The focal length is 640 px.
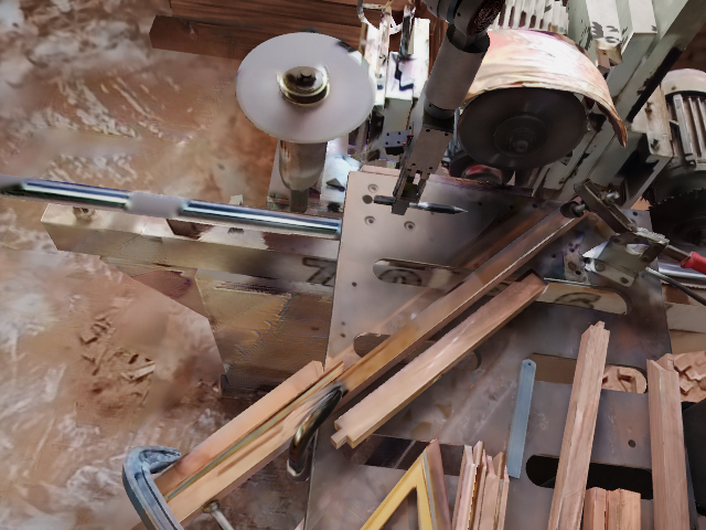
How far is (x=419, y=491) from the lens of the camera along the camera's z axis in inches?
32.38

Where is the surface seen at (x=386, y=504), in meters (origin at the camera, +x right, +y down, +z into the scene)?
(0.043, 0.302, 0.814)

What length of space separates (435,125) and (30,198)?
28.78 inches

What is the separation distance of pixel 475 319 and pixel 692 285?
46.9 centimetres

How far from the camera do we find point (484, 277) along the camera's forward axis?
0.94 m

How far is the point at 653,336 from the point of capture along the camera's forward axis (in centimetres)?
97.9

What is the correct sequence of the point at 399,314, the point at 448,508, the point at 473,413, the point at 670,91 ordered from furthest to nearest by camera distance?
the point at 670,91, the point at 399,314, the point at 473,413, the point at 448,508

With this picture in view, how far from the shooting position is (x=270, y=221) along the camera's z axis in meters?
1.11

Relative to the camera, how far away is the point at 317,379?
0.85 m

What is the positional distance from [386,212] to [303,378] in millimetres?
329

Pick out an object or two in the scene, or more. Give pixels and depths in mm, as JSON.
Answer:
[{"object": "light brown wooden strip", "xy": [395, 388], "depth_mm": 870}, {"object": "long wooden strip", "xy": [666, 478], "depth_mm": 836}, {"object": "round saw blade", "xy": [302, 88], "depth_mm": 1107}, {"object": "pen", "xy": [457, 210], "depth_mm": 977}, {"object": "chrome rod", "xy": [291, 223], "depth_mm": 1114}]

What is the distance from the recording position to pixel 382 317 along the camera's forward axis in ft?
3.13

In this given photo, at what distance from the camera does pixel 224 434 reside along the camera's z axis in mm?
799

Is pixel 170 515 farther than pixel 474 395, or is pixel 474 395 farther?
pixel 474 395

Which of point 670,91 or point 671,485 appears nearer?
point 671,485

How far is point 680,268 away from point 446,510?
641 millimetres

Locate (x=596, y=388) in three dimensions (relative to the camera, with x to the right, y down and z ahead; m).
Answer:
(0.336, 0.170, 0.889)

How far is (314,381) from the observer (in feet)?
2.79
